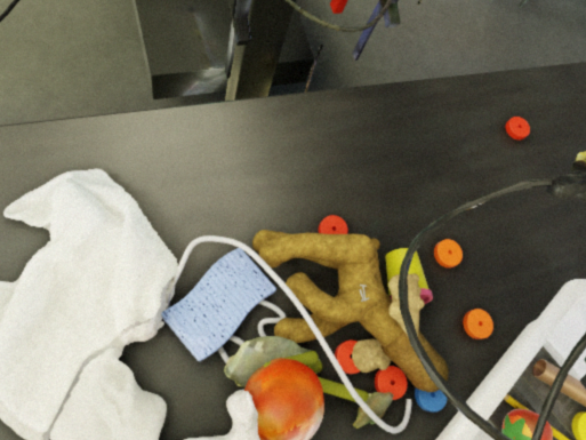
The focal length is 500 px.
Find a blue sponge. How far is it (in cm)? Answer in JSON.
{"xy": [206, 332], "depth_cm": 50.0}
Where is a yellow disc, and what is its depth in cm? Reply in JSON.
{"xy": [582, 421], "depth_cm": 53.1}
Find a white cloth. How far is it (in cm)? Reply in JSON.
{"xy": [80, 277], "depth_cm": 49.3}
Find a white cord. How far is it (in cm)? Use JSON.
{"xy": [334, 362], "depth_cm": 47.9}
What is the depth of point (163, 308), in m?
0.506
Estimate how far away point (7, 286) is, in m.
0.485
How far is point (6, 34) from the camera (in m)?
1.389
